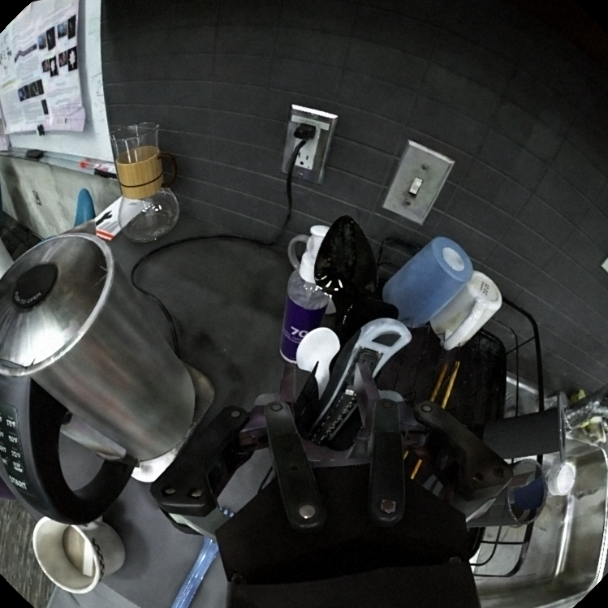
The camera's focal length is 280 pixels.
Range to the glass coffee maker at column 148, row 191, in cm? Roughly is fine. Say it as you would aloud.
forty-two centimetres
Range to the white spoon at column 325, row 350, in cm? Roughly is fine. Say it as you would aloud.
twenty-three centimetres
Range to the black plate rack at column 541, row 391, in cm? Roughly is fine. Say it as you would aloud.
twenty-eight centimetres
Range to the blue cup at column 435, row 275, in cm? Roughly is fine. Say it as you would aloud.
thirty-two centimetres
